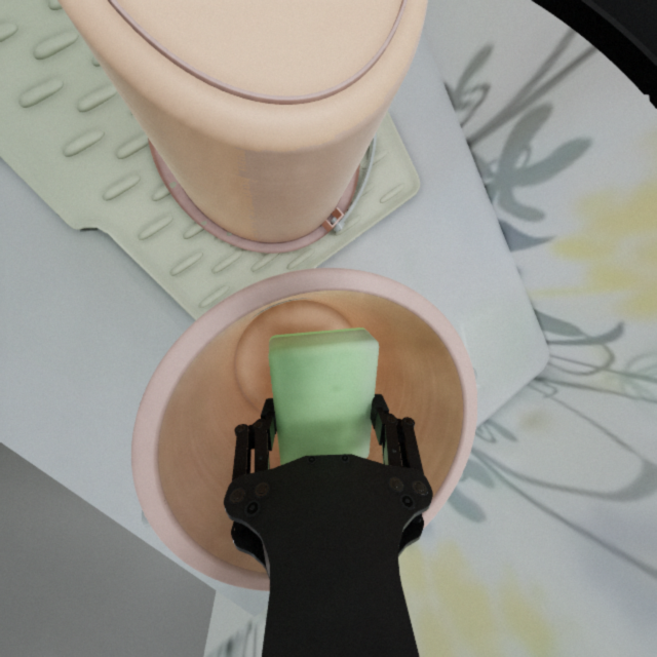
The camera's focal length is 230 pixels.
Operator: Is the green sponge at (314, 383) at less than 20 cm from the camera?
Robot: yep
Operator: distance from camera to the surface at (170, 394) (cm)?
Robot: 10.2 cm
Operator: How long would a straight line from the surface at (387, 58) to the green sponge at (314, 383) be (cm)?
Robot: 15.9 cm
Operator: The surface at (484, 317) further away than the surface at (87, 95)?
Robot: yep
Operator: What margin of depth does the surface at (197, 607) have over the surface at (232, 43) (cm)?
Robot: 105.9 cm
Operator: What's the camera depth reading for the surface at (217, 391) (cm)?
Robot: 19.3 cm
